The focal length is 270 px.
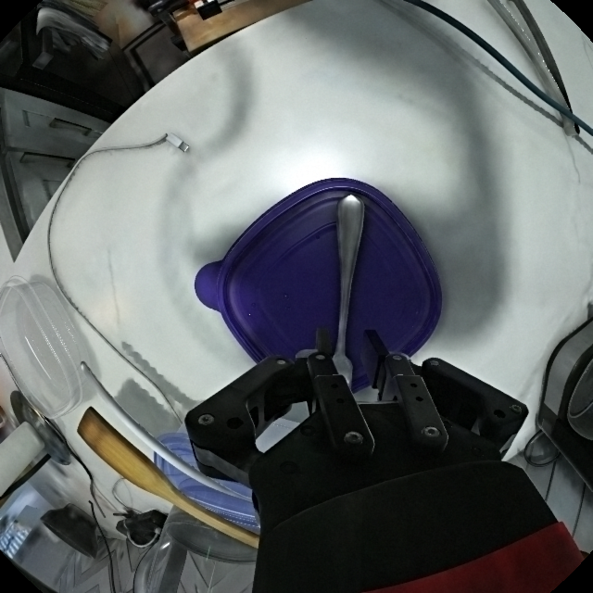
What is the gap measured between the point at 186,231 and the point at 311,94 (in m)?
0.150

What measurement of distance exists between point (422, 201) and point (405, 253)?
0.148ft

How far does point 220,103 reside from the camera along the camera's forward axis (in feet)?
0.566

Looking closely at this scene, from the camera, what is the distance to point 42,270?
21.9 centimetres

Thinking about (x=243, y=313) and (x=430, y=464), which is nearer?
(x=430, y=464)

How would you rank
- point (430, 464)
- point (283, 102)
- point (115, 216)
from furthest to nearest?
point (115, 216) > point (283, 102) > point (430, 464)

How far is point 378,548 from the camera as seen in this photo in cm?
2.5

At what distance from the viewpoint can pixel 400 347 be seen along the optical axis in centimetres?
22.3

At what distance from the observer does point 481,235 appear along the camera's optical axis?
0.193 metres

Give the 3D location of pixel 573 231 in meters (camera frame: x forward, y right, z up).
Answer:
(0.181, 0.311, 0.074)

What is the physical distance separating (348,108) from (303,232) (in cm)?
10.7

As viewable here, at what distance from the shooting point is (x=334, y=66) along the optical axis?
0.160 metres

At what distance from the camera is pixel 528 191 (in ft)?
0.579

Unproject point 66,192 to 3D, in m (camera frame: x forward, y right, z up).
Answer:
(0.194, -0.241, 0.109)

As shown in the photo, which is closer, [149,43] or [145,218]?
[145,218]

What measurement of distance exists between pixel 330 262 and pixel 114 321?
8.65 inches

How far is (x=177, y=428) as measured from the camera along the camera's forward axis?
0.265 metres
